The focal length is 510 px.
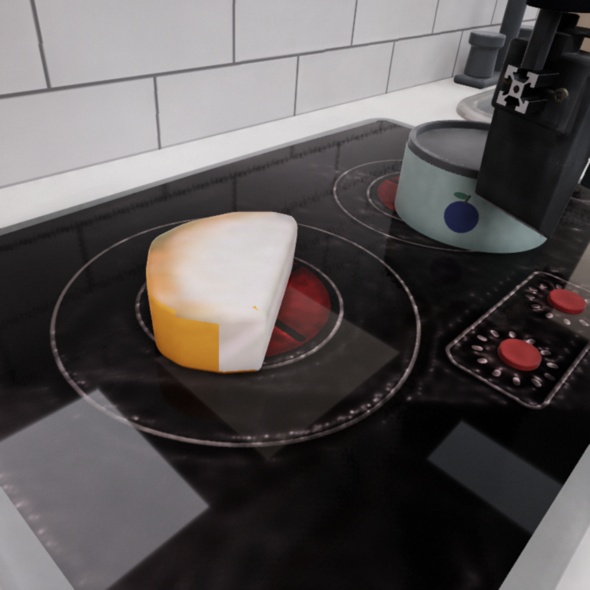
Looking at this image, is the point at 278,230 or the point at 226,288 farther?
the point at 278,230

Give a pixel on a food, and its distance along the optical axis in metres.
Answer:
(232, 256), 0.141 metres

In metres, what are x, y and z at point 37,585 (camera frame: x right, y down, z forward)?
(-0.044, 0.049, 0.087)

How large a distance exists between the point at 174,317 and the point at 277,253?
0.04 m

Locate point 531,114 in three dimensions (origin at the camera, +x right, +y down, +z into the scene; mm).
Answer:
(64, -49, 139)

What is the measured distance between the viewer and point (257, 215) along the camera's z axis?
6.35 inches

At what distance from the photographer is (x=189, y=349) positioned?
0.414 feet

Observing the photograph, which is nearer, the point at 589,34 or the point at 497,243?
the point at 589,34

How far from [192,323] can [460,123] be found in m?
0.16

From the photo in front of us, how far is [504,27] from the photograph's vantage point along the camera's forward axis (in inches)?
17.00

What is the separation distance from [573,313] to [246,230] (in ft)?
0.35

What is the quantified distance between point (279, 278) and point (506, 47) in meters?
0.41

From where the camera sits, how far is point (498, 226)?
0.18 meters

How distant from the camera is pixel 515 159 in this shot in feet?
0.50

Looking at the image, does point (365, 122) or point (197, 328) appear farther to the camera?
point (365, 122)

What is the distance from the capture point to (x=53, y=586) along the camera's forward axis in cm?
8.7

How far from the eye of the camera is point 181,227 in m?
0.15

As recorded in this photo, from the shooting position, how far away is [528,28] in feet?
1.50
